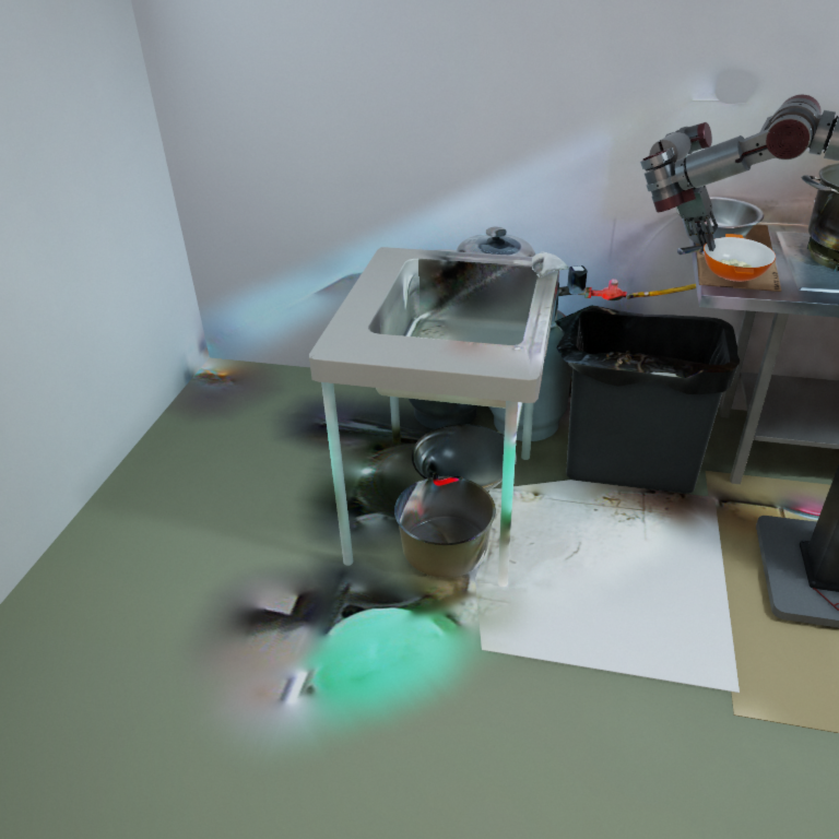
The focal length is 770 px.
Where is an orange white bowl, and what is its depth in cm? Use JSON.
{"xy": [752, 255], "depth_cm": 230.1}
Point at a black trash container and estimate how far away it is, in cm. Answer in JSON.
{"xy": [710, 353], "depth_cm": 264.3}
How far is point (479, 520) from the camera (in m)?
2.584
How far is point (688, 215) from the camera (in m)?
2.227
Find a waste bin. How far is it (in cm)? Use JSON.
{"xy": [602, 447], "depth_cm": 267.4}
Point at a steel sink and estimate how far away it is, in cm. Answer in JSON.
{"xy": [430, 333], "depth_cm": 255.8}
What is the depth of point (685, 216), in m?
2.236
